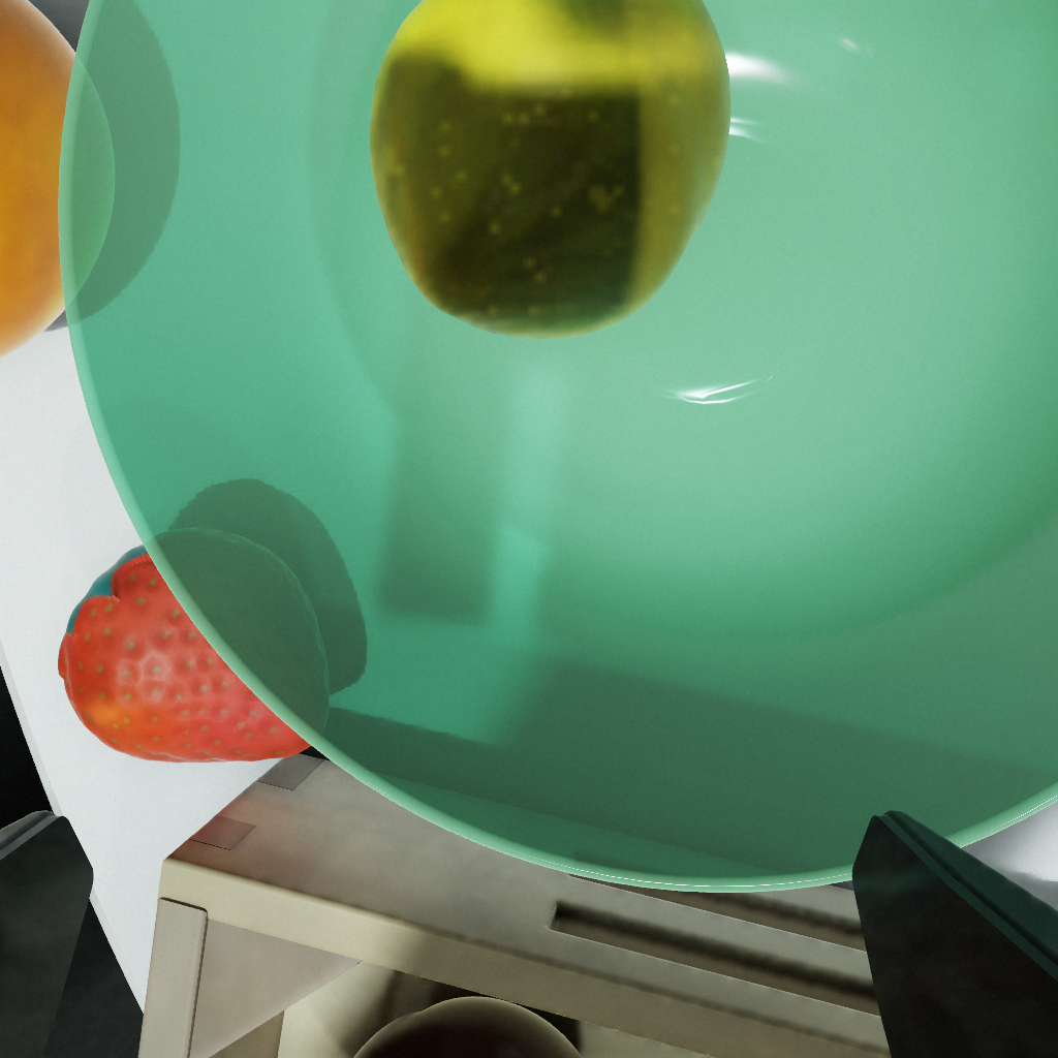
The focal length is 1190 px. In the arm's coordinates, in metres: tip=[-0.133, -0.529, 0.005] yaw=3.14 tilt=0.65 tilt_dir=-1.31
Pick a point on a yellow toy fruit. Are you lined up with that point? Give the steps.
Yellow toy fruit: at (581, 198)
Going straight down, the gripper lands at: (597, 626)
Error right in the image ~ 0.000 m
Error up in the image ~ 0.067 m
Image right, in the arm's axes = (cos(yaw), sin(yaw)) = (cos(3.14), sin(3.14)) = (-1.000, 0.002)
Image up, in the arm's axes = (-sin(yaw), cos(yaw)) = (-0.002, -1.000)
Move = error right * image right + error up * image up = 0.000 * (-1.000, 0.002) + 0.067 * (-0.002, -1.000) = (0.000, -0.067) m
Target = tip + move = (-0.133, -0.529) + (0.000, -0.067) = (-0.133, -0.596) m
Length of the move = sqrt(0.000**2 + (-0.067)**2) = 0.067 m
Lined up (within 0.02 m)? 0.067 >= 0.02, so no
